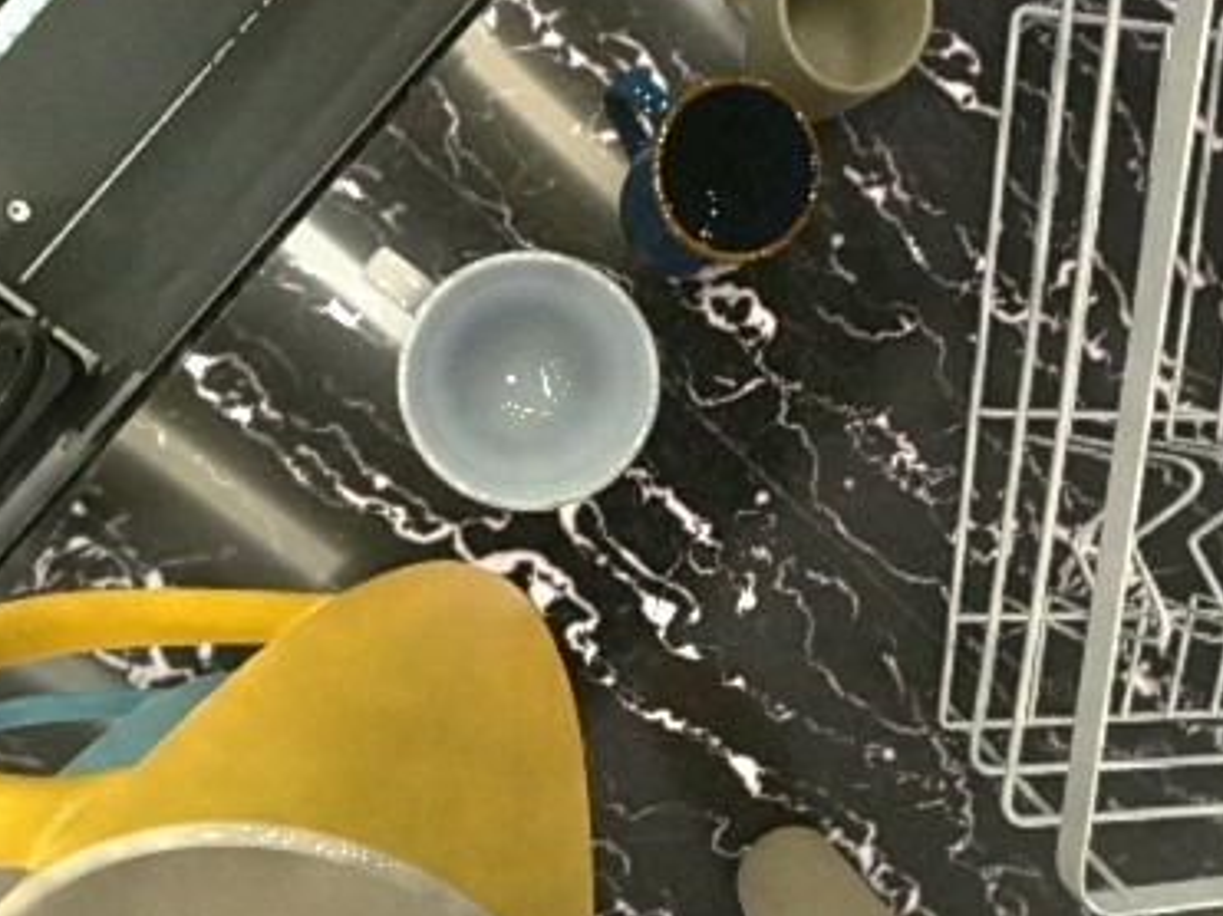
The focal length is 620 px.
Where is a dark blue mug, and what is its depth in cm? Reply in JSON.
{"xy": [723, 189], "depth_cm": 29.1}
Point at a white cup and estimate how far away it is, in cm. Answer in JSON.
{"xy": [515, 350], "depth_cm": 27.5}
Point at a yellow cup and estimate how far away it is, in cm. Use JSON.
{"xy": [314, 782], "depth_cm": 7.4}
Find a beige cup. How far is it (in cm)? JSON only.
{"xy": [858, 31], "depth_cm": 28.8}
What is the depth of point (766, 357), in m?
0.317
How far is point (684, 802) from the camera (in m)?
0.341
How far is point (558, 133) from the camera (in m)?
0.290
